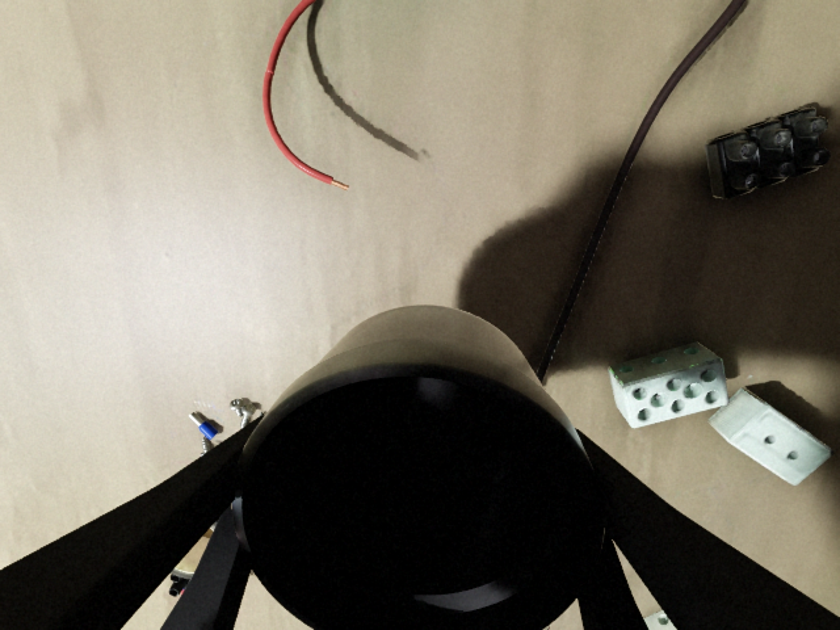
grip width for the black terminal block near [769, 162]	2.2 cm
point-to-point distance the dark wire near [574, 289]–the black terminal block near [769, 162]	7.6 cm
the white block near [668, 383] aperture needed	2.6 cm
the dark wire near [574, 289] distance from lens	17.4 cm
